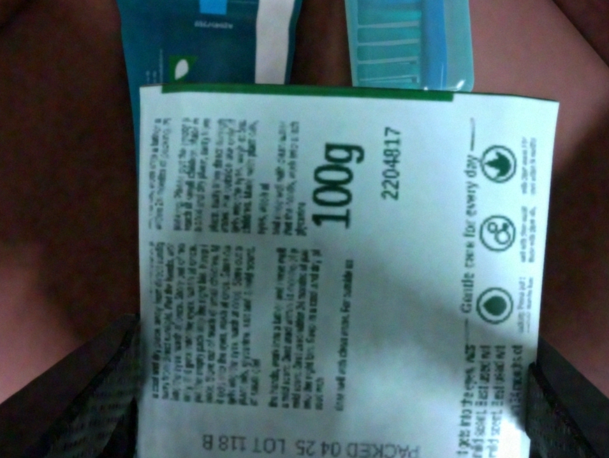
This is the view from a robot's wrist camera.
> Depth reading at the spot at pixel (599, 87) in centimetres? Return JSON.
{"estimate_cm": 13.9}
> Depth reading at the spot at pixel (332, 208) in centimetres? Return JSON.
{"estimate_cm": 8.3}
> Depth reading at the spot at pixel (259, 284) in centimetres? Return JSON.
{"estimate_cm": 8.4}
